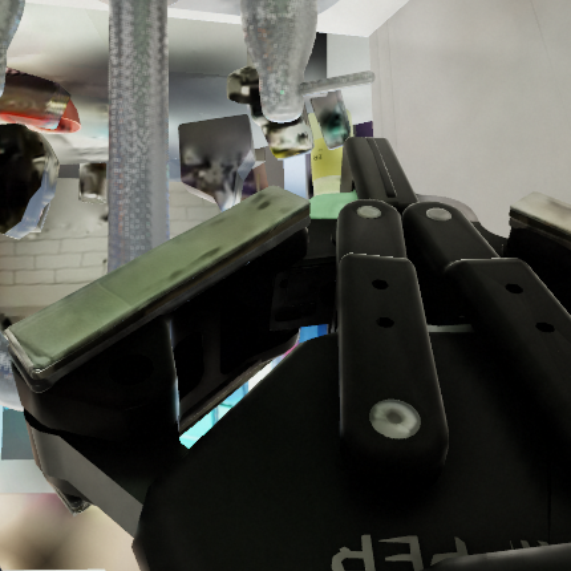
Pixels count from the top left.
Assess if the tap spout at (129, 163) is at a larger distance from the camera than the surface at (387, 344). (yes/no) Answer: Yes
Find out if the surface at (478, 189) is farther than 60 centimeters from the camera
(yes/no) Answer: No
